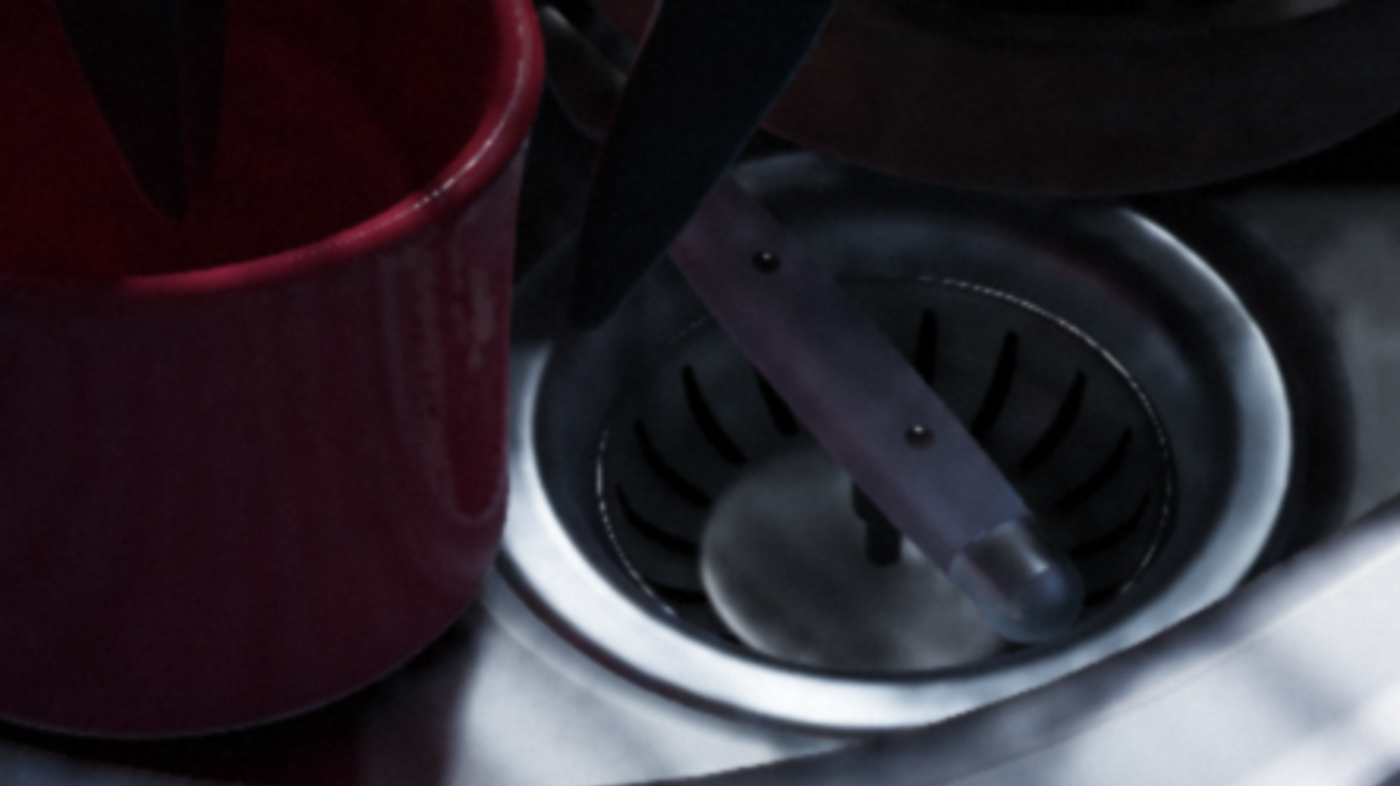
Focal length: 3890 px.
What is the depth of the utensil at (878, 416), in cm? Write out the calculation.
Actual size ≈ 1.6 cm
Edges: (834, 455), (921, 379)
Size in pixels = √((921 − 834)² + (455 − 379)²) = 116 px
Distance from the camera = focal length × actual size ÷ size in pixels = 3890 × 1.6 ÷ 116 = 53.7 cm
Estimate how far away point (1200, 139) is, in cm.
51.9
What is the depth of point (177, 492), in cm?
43.4
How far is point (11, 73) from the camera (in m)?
0.48
